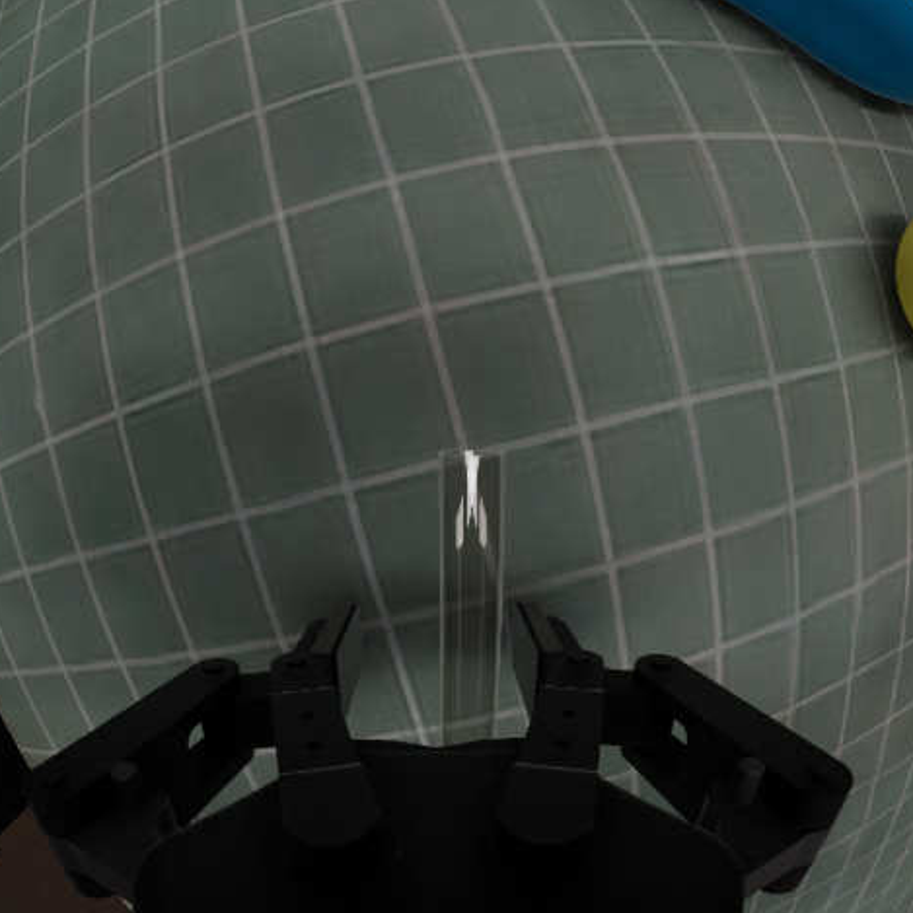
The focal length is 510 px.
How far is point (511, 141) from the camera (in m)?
0.143
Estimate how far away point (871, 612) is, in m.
0.157
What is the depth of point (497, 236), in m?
0.147
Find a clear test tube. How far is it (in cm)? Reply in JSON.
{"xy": [460, 623], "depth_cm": 14.4}
